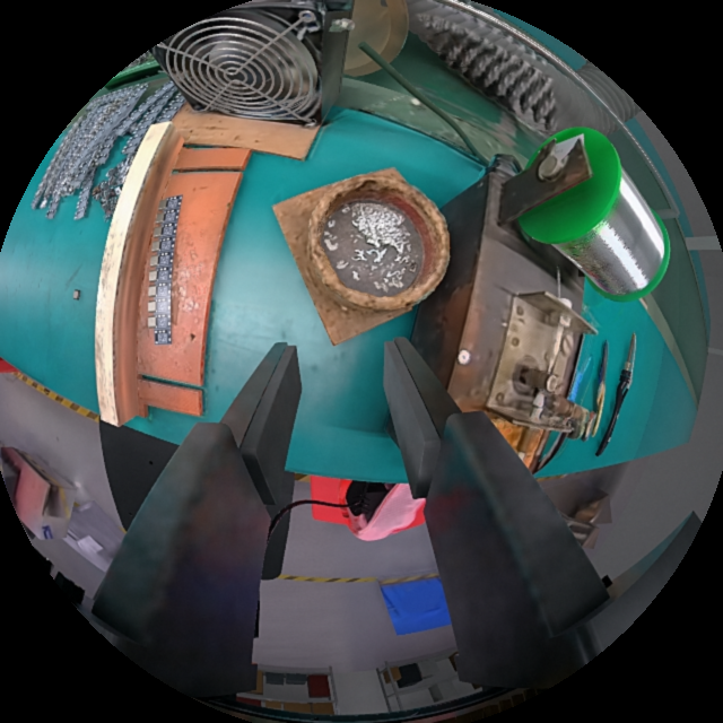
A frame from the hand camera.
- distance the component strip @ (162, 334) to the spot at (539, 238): 228 millimetres
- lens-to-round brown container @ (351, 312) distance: 171 millimetres
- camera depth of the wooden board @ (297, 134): 139 millimetres
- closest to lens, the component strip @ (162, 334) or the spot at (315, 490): the component strip @ (162, 334)
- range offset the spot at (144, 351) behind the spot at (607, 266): 65 millimetres
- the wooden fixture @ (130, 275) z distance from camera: 119 millimetres
